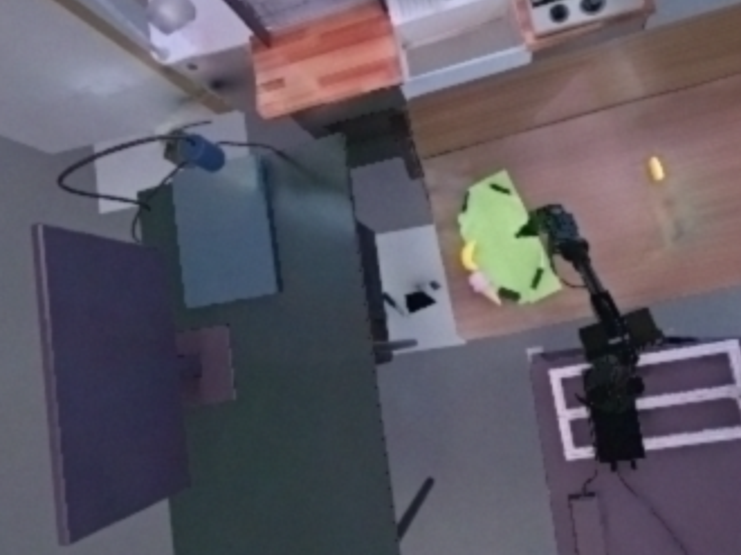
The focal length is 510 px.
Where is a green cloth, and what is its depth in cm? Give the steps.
Pixel: (513, 273)
Edges: (475, 184), (531, 303)
Size in pixels = sqrt((531 - 475)^2 + (303 - 184)^2) = 132 px
True size ≈ 28.9 cm
Depth = focal length * true size / size in pixels = 510 * 28.9 / 132 = 111.7 cm
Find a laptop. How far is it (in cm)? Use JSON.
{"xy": [234, 223], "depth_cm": 130.8}
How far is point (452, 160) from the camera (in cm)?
115.4
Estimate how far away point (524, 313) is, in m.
1.110
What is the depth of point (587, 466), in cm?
110.8
